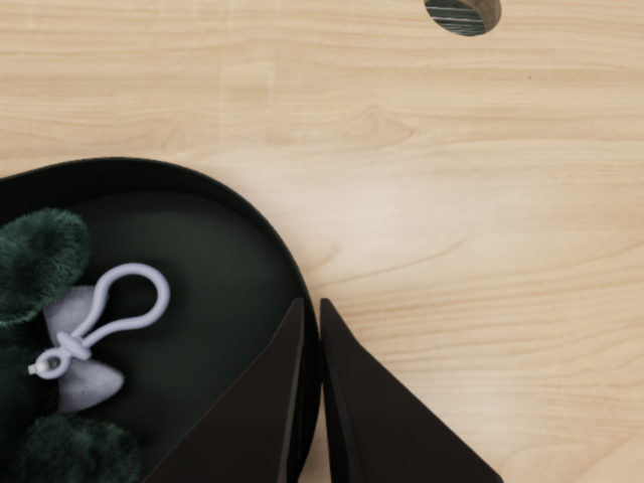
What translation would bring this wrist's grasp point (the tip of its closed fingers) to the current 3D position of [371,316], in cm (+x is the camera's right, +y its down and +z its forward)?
(2.7, 0.9, 2.6)

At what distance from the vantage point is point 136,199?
0.469ft

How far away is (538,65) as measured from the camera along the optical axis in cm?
18.2

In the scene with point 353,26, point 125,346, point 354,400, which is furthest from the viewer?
point 353,26

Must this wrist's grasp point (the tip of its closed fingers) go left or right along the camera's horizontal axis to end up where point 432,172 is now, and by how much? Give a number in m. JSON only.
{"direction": "right", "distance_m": 0.062}

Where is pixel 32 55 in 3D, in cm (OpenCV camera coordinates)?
(-15.0, -9.6, 15.9)

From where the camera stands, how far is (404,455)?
0.150 feet

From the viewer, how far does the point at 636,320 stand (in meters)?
0.150

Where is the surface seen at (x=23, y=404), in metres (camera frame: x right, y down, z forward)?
(-0.096, 0.052, 0.098)

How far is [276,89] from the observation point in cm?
16.5

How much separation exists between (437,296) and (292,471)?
9.6 cm

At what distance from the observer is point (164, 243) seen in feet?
0.457

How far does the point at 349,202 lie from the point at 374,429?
11.5cm

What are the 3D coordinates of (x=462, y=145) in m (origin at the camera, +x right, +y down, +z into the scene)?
(0.076, -0.052, 0.166)

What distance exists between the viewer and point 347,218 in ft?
0.496

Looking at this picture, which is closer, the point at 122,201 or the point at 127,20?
the point at 122,201

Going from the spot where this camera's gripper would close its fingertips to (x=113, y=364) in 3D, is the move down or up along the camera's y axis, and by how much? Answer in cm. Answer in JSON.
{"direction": "down", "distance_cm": 2.5}

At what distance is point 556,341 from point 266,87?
19.4 centimetres

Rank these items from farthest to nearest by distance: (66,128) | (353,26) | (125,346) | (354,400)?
(353,26), (66,128), (125,346), (354,400)

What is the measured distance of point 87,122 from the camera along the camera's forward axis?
0.500 ft

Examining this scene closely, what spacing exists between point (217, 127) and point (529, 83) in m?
0.180

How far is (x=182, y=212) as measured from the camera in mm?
143

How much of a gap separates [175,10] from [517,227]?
22.1cm

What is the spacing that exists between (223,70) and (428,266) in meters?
0.149

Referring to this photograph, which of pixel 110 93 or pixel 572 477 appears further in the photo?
pixel 110 93

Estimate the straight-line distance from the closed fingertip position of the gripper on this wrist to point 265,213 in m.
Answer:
0.057

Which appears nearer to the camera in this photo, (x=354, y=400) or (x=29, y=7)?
(x=354, y=400)
